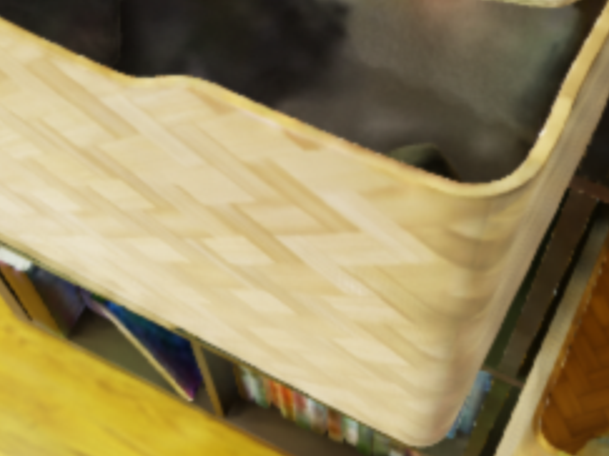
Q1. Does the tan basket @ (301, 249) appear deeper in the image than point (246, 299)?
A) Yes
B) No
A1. B

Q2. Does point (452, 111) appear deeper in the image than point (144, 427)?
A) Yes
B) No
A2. B

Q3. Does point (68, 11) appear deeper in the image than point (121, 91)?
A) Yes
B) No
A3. A

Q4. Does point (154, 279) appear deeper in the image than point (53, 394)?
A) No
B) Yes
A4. A

